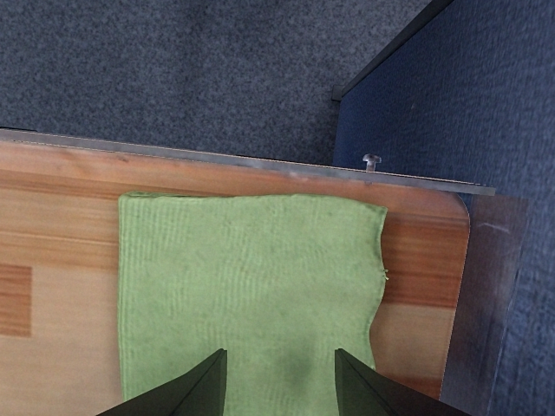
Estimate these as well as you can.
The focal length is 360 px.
lens-to-point (290,379) distance	0.143 m
closer one (point (251,290), point (34,19))	Point (251,290)
point (42,303) depth	0.148 m
